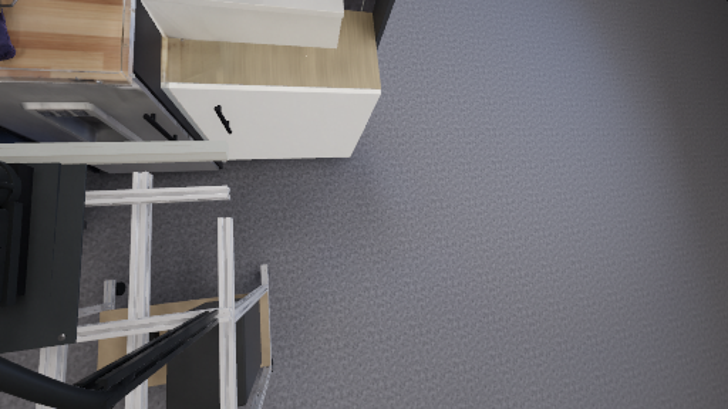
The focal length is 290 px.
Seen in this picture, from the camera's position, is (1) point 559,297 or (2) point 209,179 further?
(1) point 559,297

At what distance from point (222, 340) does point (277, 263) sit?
59.0 cm

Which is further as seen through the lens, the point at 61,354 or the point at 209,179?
the point at 209,179

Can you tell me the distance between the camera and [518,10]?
4.932ft

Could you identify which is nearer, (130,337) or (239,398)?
(130,337)

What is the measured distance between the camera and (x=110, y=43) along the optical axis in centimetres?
47.3

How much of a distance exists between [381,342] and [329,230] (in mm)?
457

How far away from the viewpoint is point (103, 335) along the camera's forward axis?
402mm

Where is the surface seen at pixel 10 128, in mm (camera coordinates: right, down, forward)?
(-758, -163, 616)

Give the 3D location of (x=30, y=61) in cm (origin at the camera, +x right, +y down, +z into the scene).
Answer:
(-51.5, -22.1, 44.4)

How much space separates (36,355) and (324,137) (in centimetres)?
107.2

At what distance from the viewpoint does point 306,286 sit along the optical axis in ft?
3.409

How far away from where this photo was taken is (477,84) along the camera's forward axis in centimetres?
136.1

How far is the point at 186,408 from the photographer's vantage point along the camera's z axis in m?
0.612

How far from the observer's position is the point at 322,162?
113.4 centimetres

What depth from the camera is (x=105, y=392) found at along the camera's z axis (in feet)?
0.619

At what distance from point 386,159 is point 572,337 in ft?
3.607
